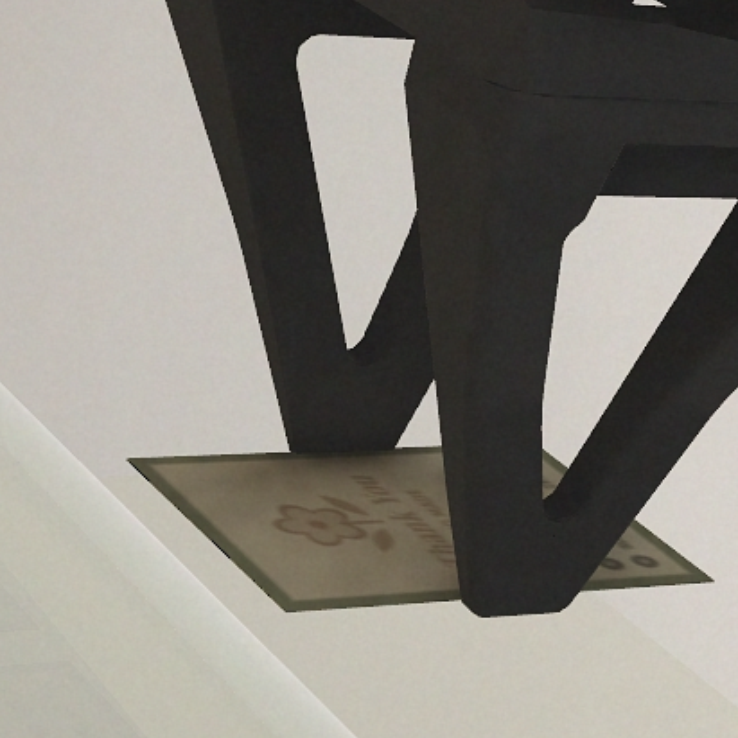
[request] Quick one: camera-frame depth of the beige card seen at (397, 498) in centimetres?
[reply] Close to 41.3cm.
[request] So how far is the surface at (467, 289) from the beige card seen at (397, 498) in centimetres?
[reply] Straight line: 6.6cm.
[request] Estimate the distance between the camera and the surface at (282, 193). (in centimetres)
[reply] That's 40.5cm.
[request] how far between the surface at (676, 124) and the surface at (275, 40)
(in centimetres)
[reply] Straight line: 7.1cm.
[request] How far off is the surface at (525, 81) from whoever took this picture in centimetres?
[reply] Depth: 33.3cm.
